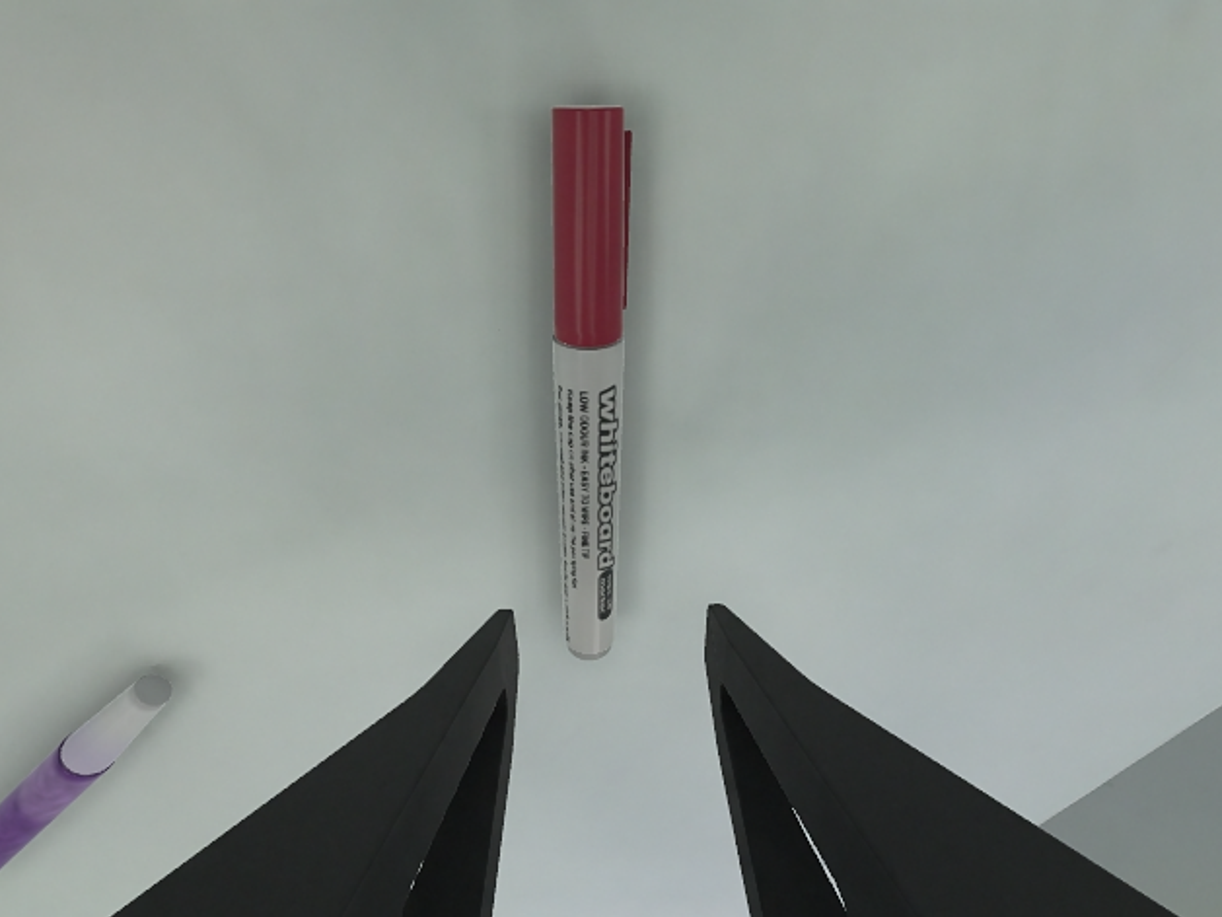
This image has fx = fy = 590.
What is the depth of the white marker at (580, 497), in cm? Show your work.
Real span ≈ 1.6 cm
Opposite edges: (558, 497), (618, 497)
Apparent span = 618 - 558 = 60 px
Distance from the camera = focal length · real span / apparent span = 590 · 1.6 / 60 = 15.7 cm
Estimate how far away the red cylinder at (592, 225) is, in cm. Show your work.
Real span ≈ 1.5 cm
Opposite edges: (553, 225), (628, 225)
Apparent span = 628 - 553 = 75 px
Distance from the camera = focal length · real span / apparent span = 590 · 1.5 / 75 = 11.8 cm
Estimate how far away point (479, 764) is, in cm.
9.7
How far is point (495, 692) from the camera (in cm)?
9.4
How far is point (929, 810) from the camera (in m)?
0.053
